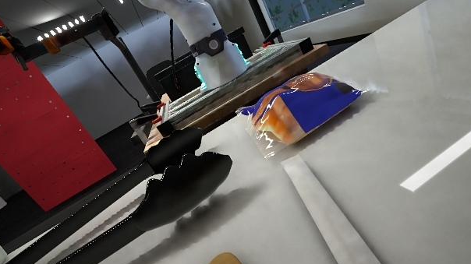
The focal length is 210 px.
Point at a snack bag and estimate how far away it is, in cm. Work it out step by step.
Position in the image: (282, 128)
Edges: (250, 135), (342, 81)
Size in pixels = sqrt((342 - 250)**2 + (135 - 81)**2) = 107 px
Real size ~ 10.4 cm
Depth = focal length * real size / size in pixels = 210 * 10.4 / 107 = 20.4 cm
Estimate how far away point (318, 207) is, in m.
0.112
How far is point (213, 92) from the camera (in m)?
0.603
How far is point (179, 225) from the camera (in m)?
0.164
